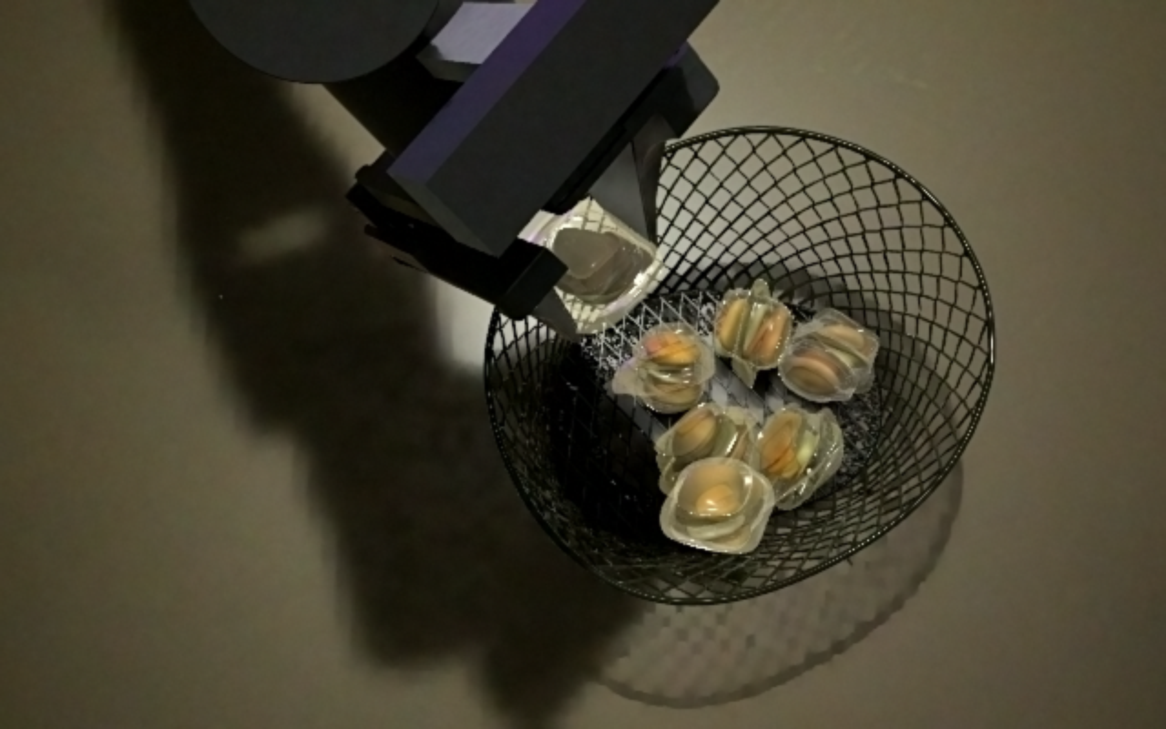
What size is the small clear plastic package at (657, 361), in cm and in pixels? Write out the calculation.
Real size ≈ 3.7 cm
Edge pixels: (632, 346), (704, 389)
Size in pixels = √((704 − 632)² + (389 − 346)²) = 84 px
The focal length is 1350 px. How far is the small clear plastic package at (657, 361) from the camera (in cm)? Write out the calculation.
Depth = focal length × real size ÷ size in pixels = 1350 × 3.7 ÷ 84 = 59.5 cm
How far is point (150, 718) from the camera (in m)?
0.595
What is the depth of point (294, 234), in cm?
64.5
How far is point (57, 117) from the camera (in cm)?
66.1
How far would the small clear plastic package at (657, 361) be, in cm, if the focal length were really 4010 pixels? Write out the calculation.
Depth = focal length × real size ÷ size in pixels = 4010 × 3.7 ÷ 84 = 176.6 cm
